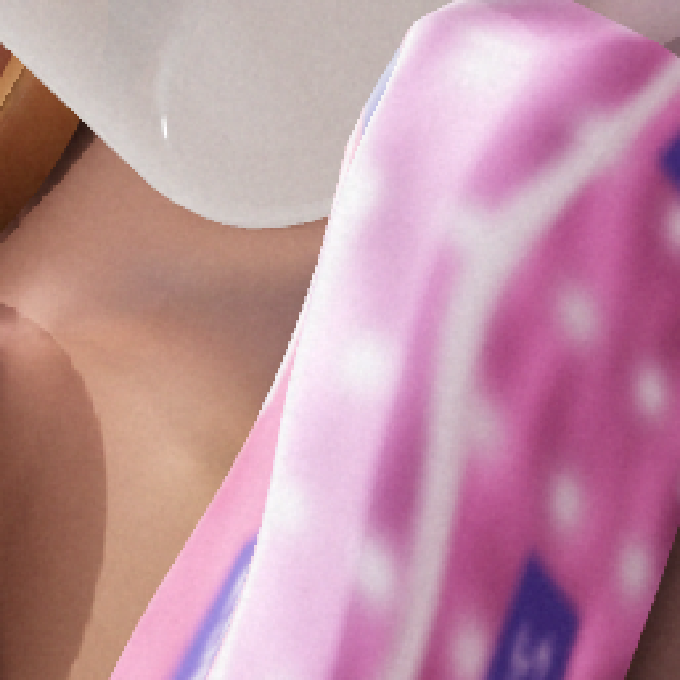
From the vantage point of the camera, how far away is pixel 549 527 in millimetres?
563

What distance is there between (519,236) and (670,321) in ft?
0.162

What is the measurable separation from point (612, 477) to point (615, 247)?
0.153ft

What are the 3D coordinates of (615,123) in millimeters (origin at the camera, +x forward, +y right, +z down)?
(572, 55, -43)

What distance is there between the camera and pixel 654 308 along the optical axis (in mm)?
587

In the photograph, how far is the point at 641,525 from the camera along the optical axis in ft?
1.930

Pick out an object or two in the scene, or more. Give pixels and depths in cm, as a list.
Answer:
- pink plastic package (482,564): 54.8 cm

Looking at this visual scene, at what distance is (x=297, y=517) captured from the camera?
1.768 ft

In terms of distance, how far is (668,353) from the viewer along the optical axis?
1.942 ft

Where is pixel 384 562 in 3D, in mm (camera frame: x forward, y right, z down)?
(534, 8, 41)

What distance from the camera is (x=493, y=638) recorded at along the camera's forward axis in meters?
0.551

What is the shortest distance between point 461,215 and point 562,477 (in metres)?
0.056

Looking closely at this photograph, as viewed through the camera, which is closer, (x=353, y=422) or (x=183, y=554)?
(x=353, y=422)

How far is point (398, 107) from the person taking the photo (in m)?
0.573

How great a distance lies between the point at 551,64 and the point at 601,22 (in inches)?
0.84

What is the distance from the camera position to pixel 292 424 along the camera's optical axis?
21.51 inches

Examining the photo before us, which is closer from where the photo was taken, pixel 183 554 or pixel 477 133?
pixel 477 133
